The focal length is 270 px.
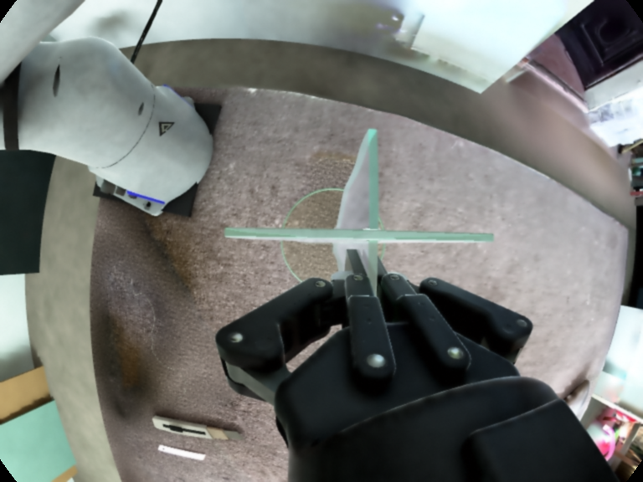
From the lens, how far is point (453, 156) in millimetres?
364

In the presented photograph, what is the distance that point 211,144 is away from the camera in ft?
1.11

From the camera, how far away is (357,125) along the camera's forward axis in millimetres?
356

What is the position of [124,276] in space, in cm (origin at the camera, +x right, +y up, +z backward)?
(-31.2, -5.6, -34.1)

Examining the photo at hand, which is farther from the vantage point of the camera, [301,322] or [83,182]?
[83,182]

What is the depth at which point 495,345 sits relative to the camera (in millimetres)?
84

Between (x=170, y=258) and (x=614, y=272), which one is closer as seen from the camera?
(x=170, y=258)

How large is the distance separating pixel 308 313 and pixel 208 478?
0.54 meters

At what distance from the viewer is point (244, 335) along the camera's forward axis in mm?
83

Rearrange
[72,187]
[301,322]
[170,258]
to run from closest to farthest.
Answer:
[301,322], [170,258], [72,187]

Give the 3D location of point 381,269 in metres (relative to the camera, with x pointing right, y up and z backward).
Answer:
(0.032, -0.015, -0.141)

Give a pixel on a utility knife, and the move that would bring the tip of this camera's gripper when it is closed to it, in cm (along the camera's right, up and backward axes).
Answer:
[177,427], offset (-26.8, -30.2, -16.0)

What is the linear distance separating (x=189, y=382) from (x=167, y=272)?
0.18 metres

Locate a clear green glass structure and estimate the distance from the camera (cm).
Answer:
(330, 224), 32.9 cm

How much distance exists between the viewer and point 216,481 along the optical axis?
34.7 centimetres

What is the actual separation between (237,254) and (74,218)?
59.93 inches

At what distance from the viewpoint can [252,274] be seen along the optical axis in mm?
350

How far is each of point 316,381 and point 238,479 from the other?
1.717ft

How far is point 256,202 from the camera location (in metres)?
0.35
